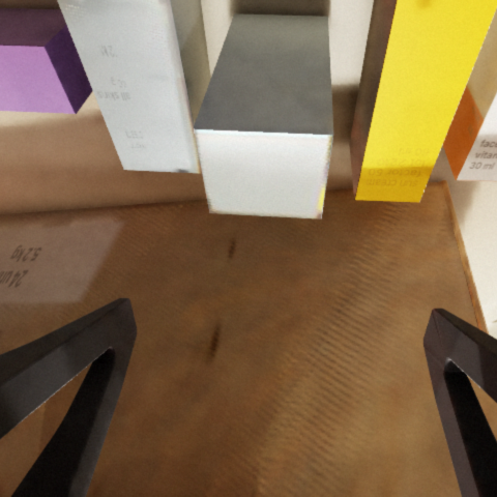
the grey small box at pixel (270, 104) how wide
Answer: 53 mm
